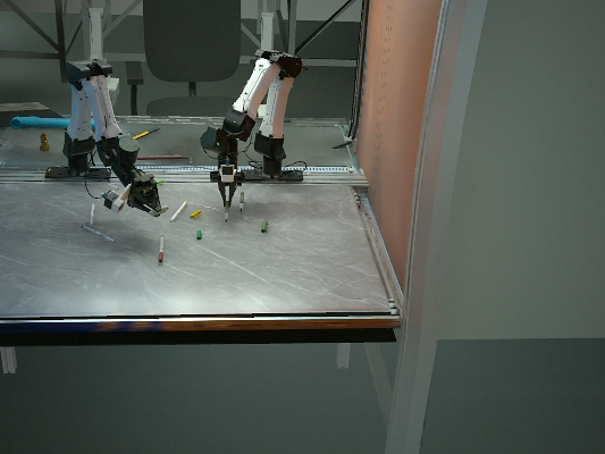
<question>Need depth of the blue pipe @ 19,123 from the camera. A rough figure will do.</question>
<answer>304 cm</answer>
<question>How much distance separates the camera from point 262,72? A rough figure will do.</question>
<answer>258 cm</answer>
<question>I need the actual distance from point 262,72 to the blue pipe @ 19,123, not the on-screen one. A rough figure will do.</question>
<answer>99 cm</answer>
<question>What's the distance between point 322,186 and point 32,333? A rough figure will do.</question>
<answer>106 cm</answer>
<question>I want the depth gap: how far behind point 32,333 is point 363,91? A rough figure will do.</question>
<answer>79 cm</answer>
